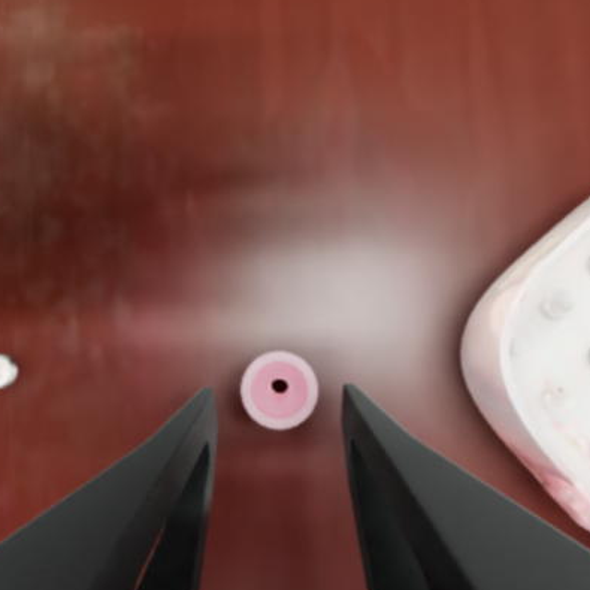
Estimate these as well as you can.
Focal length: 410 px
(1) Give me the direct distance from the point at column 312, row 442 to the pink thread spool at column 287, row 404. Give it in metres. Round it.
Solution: 0.03m
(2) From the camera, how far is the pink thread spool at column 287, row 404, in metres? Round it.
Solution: 0.12m
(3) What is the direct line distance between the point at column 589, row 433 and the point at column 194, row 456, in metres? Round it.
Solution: 0.14m
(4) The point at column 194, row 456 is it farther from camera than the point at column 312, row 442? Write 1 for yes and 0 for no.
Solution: 0
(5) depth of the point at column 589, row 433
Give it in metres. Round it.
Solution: 0.15m
